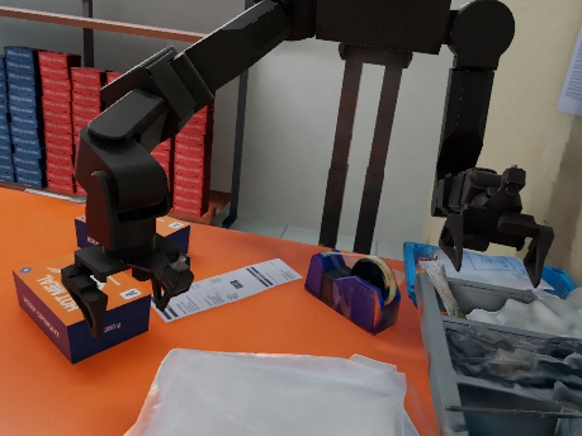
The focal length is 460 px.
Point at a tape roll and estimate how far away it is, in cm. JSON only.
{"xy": [374, 270], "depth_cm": 72.0}
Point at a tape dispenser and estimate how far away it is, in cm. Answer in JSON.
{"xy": [337, 283], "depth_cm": 74.7}
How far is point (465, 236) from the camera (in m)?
0.687
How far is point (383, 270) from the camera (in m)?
0.706
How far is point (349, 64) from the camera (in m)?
1.072
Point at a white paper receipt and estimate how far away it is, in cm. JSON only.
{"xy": [203, 298], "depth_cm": 74.1}
